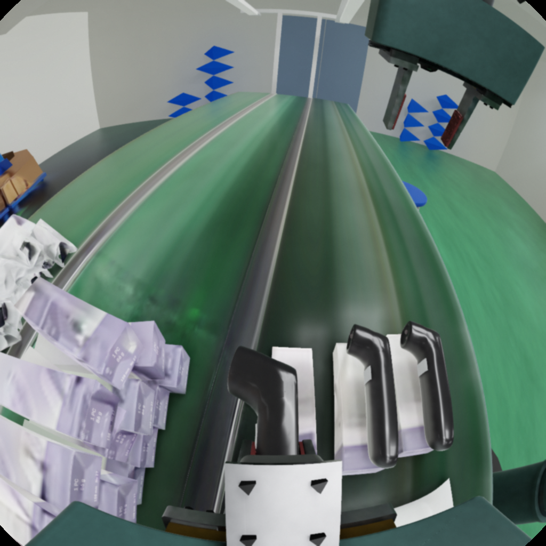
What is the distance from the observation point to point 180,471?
0.684 feet

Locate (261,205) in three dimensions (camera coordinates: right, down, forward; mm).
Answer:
(-26, -155, 568)

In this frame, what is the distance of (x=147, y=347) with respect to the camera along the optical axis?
0.22 meters

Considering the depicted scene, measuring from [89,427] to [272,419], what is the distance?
0.14 metres

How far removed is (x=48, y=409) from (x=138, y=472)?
12.4 centimetres

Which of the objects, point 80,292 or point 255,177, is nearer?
point 80,292

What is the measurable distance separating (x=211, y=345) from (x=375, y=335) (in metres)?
0.21

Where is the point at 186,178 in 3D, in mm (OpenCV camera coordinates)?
(-239, -263, 651)

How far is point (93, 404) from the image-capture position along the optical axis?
0.461ft

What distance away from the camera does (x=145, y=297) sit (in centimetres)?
36.8

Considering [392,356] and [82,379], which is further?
[392,356]

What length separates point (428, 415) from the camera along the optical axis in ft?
0.67

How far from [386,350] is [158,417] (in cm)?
25.1

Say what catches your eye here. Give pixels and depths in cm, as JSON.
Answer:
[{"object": "product box", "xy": [66, 402], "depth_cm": 13.1}]

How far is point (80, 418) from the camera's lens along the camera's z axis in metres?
0.13

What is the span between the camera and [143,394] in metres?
0.20

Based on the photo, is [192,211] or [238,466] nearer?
[238,466]

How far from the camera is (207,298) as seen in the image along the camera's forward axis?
1.240 feet
